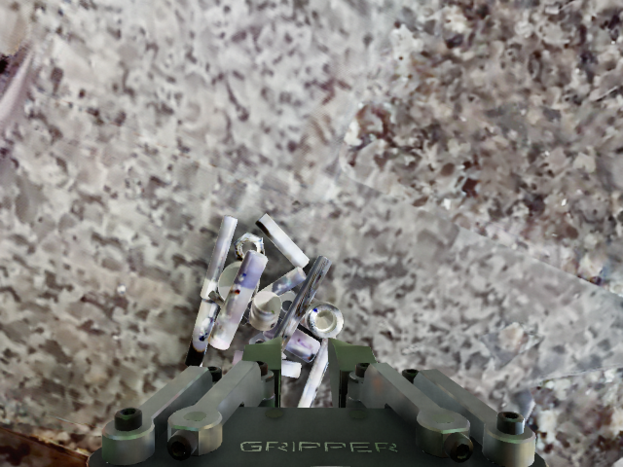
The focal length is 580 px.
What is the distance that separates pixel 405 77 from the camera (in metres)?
0.261

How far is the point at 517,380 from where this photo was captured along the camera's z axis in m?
0.280

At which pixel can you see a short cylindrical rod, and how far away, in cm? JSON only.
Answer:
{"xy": [252, 268], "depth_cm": 24.6}

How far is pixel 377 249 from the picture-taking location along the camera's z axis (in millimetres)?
269

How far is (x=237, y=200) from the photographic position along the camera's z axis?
0.867 feet

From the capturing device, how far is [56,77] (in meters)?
0.255

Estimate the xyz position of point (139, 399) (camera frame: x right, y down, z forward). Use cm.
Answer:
(-8.2, 7.9, 27.3)

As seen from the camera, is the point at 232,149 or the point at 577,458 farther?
the point at 577,458

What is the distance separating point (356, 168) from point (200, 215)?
0.075 m

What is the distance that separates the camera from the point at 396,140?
10.39 inches

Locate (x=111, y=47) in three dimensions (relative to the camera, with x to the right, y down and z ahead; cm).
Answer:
(-8.8, -8.2, 25.4)

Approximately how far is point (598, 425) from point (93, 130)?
0.278 meters

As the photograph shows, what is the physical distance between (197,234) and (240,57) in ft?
0.270

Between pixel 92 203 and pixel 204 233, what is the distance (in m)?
0.052

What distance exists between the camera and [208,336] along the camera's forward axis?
0.265 meters

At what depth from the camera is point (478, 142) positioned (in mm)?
265

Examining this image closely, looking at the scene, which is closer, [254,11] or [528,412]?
[254,11]
